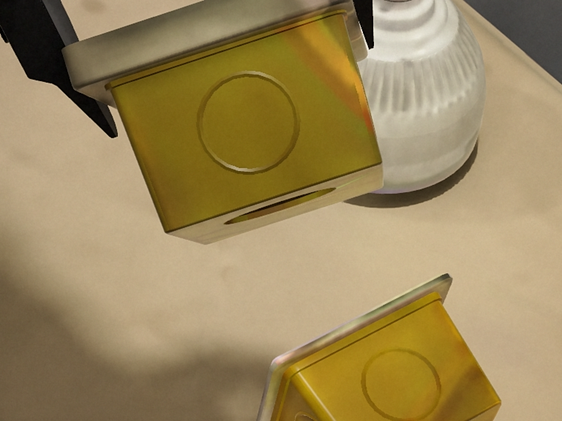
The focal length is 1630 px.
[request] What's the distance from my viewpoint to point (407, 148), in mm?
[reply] 665
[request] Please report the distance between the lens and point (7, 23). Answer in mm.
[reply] 407
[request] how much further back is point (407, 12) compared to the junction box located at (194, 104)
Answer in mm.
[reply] 240
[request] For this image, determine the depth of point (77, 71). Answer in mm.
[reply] 403
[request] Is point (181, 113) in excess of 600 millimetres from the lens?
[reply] No
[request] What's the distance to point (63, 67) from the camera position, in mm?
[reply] 419
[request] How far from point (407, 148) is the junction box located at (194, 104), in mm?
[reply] 267
